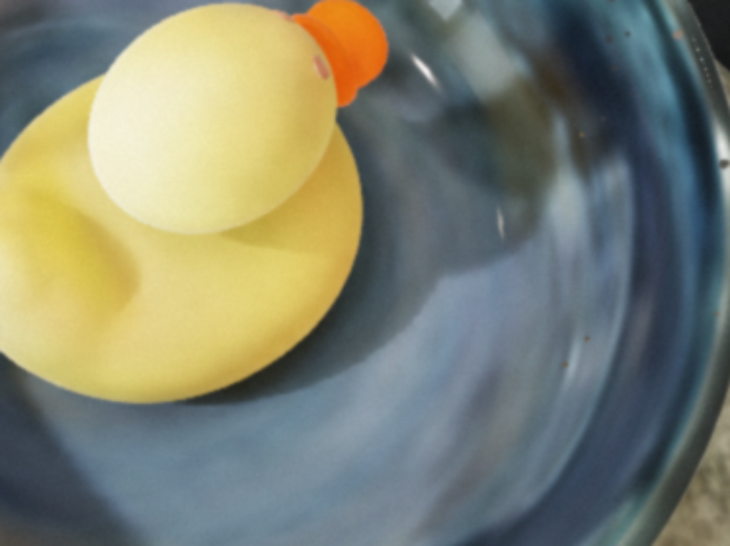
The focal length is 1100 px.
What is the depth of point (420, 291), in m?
0.218
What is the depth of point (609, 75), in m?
0.205
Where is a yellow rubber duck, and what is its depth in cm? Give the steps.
Position in the image: (192, 258)
Endpoints: (5, 356), (386, 58)
Span in the image = sqrt((386 - 5)**2 + (356 - 58)**2) = 484 px
Physical span ~ 7.8 cm
Distance = focal length * physical span / span in the image = 1100 * 7.8 / 484 = 17.7 cm
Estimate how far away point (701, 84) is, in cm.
18.3
